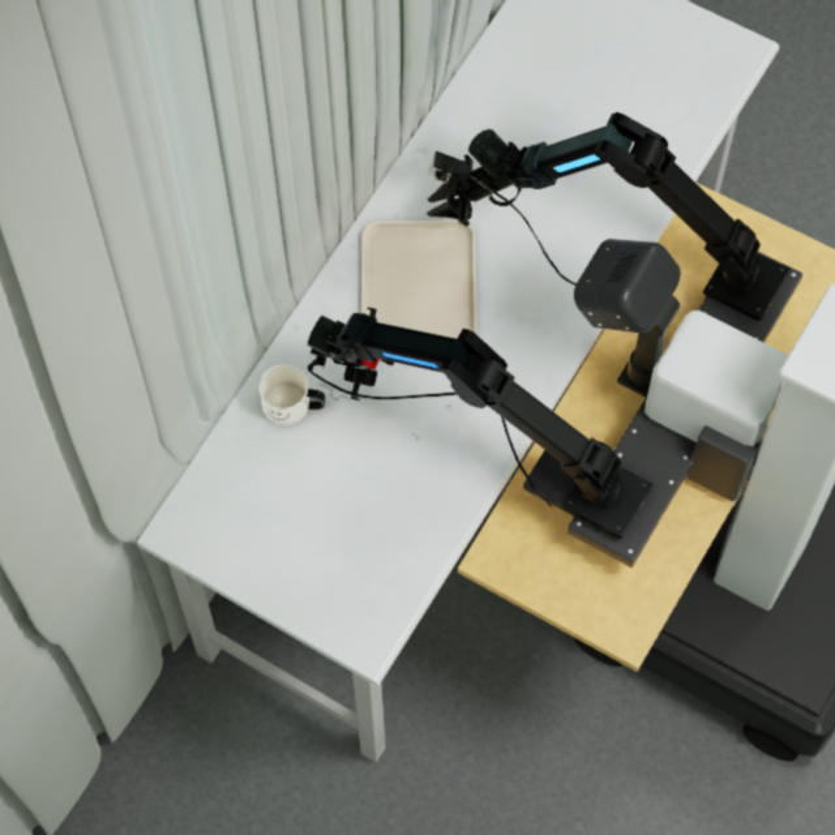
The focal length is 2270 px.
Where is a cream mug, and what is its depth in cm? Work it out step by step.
Location: (278, 399)
Endpoints: (263, 373), (305, 414)
Span in the image = √((305 - 263)² + (414 - 373)²) = 59 px
Real span ≈ 11.4 cm
Depth = focal length × real span / span in the image = 2270 × 11.4 / 59 = 438.6 cm
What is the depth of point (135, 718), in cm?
491.6
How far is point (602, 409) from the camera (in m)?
4.316
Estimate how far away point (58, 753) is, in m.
4.518
